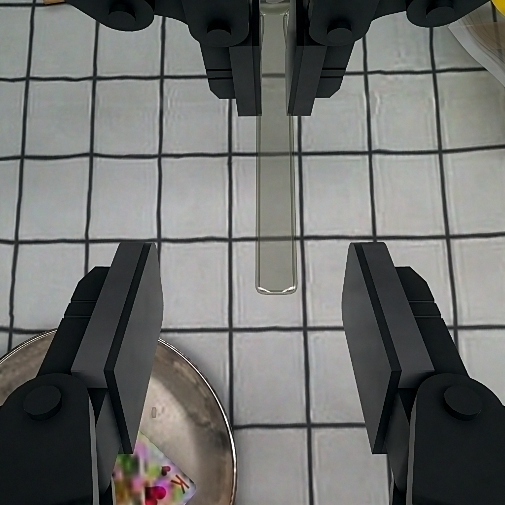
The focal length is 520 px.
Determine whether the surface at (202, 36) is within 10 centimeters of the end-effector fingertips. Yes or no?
yes
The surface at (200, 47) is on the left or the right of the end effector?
In this image, the surface at (200, 47) sits on the gripper's left.
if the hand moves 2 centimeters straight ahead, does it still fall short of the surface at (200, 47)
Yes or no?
yes
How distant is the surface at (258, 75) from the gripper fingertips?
Measured at the fingertips, my distance to the surface at (258, 75) is 5.1 centimeters.
